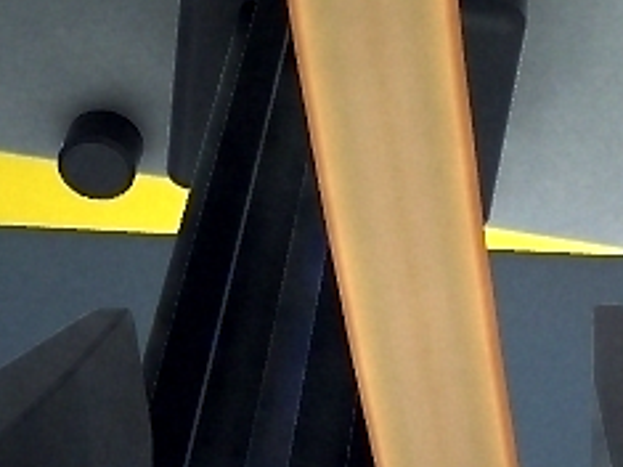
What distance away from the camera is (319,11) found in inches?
8.84

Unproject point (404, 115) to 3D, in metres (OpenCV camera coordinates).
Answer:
(0.010, -0.013, 0.231)

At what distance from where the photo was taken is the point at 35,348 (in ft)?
0.478

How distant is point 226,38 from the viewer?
985 millimetres

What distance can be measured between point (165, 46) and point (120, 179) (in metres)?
0.072

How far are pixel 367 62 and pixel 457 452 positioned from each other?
59mm

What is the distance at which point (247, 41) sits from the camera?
0.914 meters

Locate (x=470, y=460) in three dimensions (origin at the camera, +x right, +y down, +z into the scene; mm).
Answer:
(20, 28, 263)

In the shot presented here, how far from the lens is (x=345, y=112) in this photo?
0.232 m

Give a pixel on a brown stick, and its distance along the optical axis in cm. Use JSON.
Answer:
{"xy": [414, 325], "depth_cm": 25.0}

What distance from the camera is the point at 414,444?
26.2 cm

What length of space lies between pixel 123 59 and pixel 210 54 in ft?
0.387

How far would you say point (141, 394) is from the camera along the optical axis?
16.0cm

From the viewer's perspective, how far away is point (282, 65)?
92.9 cm
